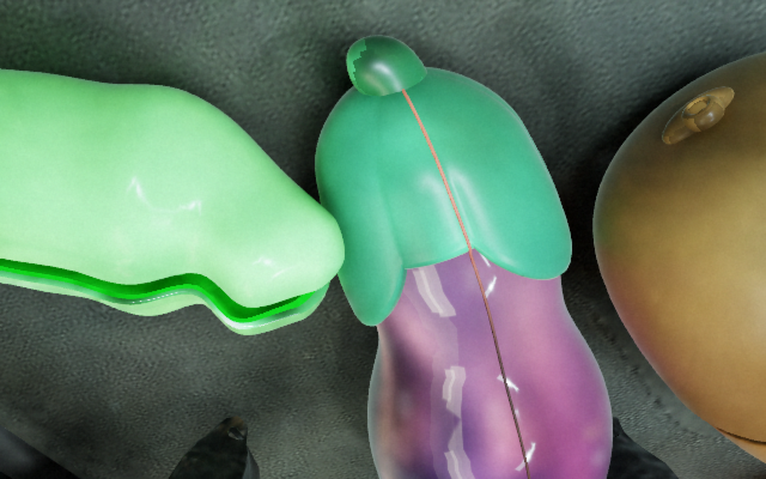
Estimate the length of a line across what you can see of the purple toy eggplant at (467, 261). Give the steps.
Physical span ≈ 2.8 cm
Opposite edges: (342, 287), (570, 240)
Apparent span = √((570 - 342)² + (287 - 240)²) = 233 px
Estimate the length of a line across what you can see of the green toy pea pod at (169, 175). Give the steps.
Physical span ≈ 2.2 cm
Opposite edges: (150, 282), (185, 91)
Apparent span = √((185 - 150)² + (282 - 91)²) = 194 px
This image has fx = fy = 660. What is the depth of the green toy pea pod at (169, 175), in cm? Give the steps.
Depth = focal length × physical span / apparent span = 660 × 2.2 / 194 = 7.5 cm
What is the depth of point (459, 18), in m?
0.087
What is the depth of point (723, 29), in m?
0.088
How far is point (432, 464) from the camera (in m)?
0.087
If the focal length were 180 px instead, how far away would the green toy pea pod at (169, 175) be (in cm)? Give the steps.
Depth = focal length × physical span / apparent span = 180 × 2.2 / 194 = 2.0 cm
